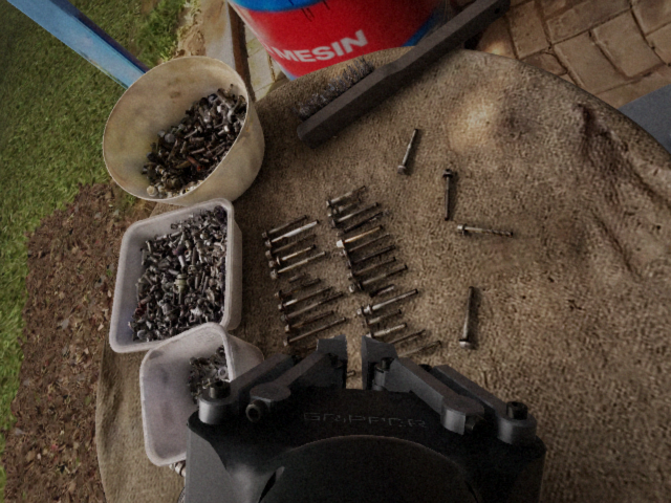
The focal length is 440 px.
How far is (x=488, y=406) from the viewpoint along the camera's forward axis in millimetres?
121

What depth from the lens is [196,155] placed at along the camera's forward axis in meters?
0.51

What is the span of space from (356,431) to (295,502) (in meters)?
0.04

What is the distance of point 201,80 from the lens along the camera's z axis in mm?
483

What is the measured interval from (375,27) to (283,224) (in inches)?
34.62

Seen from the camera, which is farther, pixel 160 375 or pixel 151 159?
pixel 151 159

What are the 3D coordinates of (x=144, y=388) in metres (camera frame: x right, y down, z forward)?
(-0.169, 0.121, 0.393)

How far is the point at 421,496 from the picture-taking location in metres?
0.07

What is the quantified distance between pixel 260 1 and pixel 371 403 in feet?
3.71

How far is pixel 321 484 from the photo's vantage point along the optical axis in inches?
2.99

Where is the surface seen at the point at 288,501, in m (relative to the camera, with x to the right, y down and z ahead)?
(-0.008, 0.043, 0.076)

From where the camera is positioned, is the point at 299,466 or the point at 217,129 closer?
the point at 299,466

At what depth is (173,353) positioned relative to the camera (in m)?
0.41

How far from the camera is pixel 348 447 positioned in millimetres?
85

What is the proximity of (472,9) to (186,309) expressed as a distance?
15.71 inches

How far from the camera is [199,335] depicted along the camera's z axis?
0.40 meters

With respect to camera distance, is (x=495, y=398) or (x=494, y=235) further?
(x=494, y=235)
